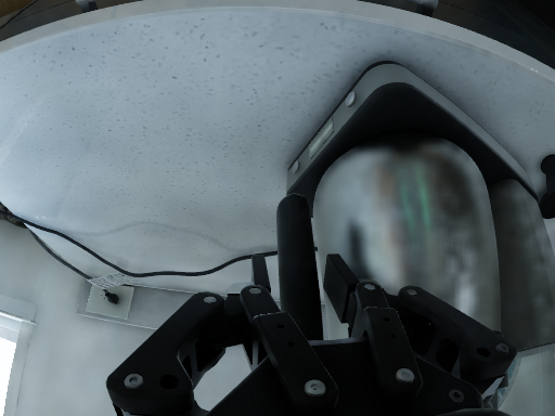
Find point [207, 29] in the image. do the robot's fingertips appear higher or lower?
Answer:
The robot's fingertips are lower in the image.
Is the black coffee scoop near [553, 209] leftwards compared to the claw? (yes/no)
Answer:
No
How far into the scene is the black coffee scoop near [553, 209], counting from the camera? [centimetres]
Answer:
Estimated at 25.4 cm.
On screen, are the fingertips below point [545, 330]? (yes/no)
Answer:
No.
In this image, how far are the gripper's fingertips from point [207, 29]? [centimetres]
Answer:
It's 17.4 cm.
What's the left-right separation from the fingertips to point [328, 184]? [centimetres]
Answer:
Estimate: 3.6 cm right.
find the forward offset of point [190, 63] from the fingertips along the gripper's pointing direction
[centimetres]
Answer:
Still 9.3 cm.
